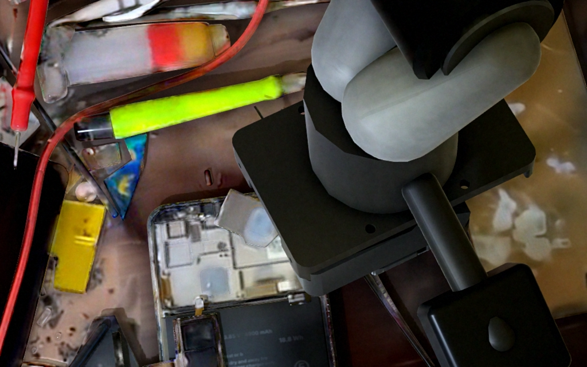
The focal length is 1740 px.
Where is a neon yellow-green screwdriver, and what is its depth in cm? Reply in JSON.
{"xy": [136, 120], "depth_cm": 82.7}
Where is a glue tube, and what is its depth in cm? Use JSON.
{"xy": [58, 46], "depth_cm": 83.4}
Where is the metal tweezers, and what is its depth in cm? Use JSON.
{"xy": [377, 284], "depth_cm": 79.4}
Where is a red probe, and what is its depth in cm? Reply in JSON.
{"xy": [30, 55], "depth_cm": 81.1}
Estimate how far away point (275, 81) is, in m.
0.835
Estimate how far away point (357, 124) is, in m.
0.605
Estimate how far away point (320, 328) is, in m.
0.782
